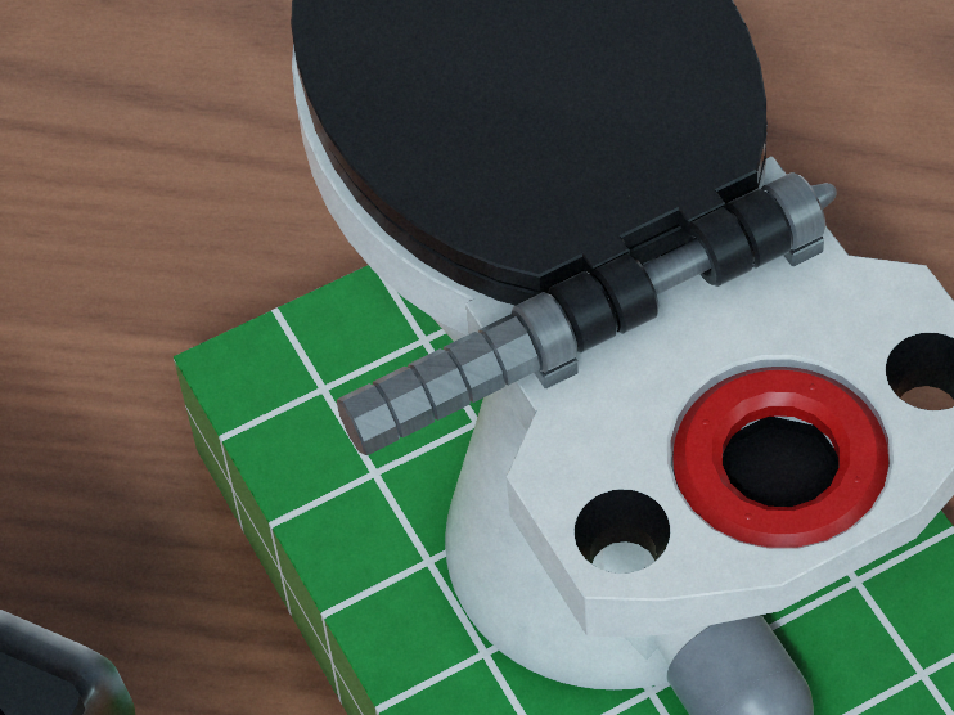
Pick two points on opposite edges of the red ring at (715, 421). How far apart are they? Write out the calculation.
True span ≈ 3.8 cm
Edge pixels: (673, 457), (888, 457)
Span in pixels = 888 − 673 = 215 px
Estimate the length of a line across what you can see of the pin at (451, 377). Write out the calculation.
True span ≈ 3.6 cm
Edge pixels: (345, 430), (532, 338)
Span in pixels = √((532 − 345)² + (430 − 338)²) = 208 px
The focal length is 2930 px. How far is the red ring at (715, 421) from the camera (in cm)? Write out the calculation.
Depth = focal length × true span ÷ span in pixels = 2930 × 3.8 ÷ 215 = 51.8 cm
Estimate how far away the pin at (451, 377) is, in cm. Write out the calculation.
Depth = focal length × true span ÷ span in pixels = 2930 × 3.6 ÷ 208 = 50.7 cm
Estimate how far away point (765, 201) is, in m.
0.531
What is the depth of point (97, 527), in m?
0.698
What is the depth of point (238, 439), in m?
0.663
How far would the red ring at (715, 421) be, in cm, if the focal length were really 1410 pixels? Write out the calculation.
Depth = focal length × true span ÷ span in pixels = 1410 × 3.8 ÷ 215 = 24.9 cm
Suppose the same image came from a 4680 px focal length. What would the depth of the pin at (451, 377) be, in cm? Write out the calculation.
Depth = focal length × true span ÷ span in pixels = 4680 × 3.6 ÷ 208 = 81.0 cm
